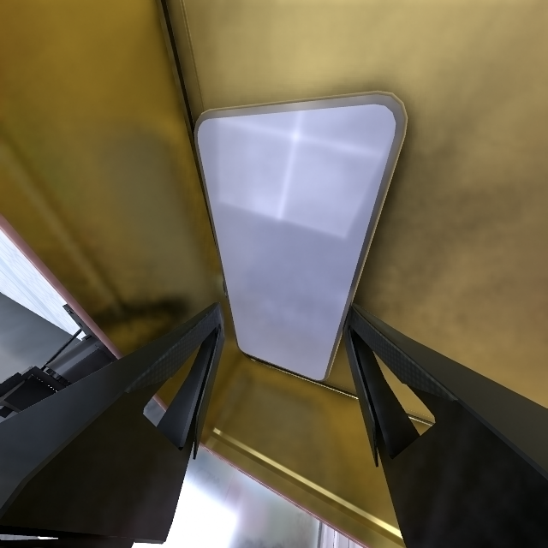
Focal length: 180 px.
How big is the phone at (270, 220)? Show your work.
Real size ≈ 13.7 cm
Opposite edges: (234, 336), (310, 97)
Size in pixels = √((310 − 234)² + (336 − 97)²) = 251 px
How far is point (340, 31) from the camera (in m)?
0.051
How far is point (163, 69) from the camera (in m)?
0.067
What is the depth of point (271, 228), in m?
0.080
